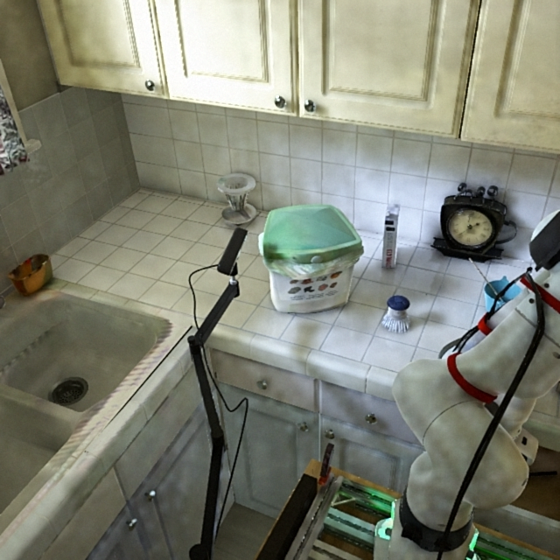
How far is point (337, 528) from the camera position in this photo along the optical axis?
1.122 metres

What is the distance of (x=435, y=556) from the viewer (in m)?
0.958

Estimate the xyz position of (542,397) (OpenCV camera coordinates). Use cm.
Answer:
(59.5, 26.6, 131.4)

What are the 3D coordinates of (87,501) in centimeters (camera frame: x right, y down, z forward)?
(-41.2, 47.4, 123.9)

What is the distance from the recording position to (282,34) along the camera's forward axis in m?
1.340

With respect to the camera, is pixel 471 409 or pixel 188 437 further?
pixel 188 437

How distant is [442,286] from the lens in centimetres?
165.6

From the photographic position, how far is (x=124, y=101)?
79.48 inches

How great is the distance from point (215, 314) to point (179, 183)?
940 millimetres

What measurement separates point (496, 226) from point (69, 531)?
1335 mm

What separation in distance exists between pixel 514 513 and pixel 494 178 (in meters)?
0.896

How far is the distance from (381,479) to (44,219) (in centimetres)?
127.6

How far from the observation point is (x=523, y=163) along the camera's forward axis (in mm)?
1572

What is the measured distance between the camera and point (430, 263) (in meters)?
1.747

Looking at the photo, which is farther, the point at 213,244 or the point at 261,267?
the point at 213,244

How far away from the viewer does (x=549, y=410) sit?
1.283 m

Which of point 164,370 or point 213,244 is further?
point 213,244
